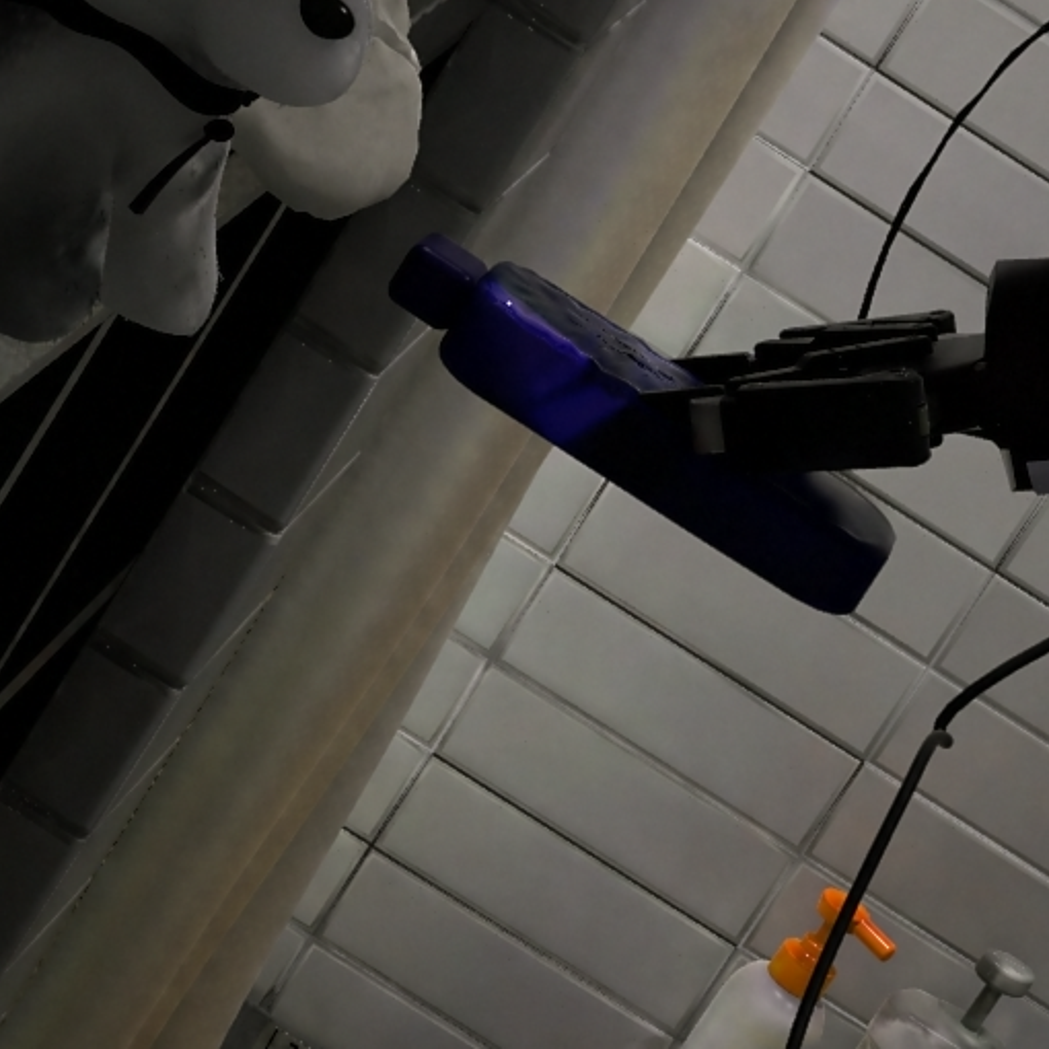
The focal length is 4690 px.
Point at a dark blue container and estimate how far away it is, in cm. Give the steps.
Position in the image: (774, 521)
Opposite edges: (462, 305), (878, 573)
Size in pixels = √((878 - 462)² + (573 - 305)²) = 495 px
Physical size ≈ 15.8 cm
Distance = focal length · physical size / size in pixels = 4690 · 15.8 / 495 = 149.7 cm
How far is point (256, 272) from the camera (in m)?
1.745
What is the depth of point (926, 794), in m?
2.939
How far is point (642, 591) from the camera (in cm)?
292.4
